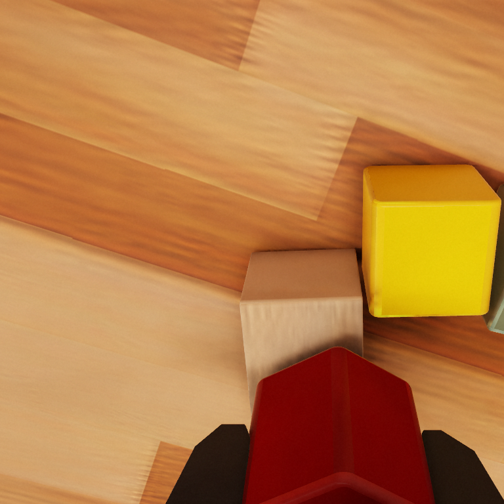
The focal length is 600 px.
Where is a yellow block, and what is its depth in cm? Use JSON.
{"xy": [431, 218], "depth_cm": 13.4}
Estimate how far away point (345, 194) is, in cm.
16.3
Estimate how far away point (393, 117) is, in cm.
15.4
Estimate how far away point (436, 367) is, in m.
0.187
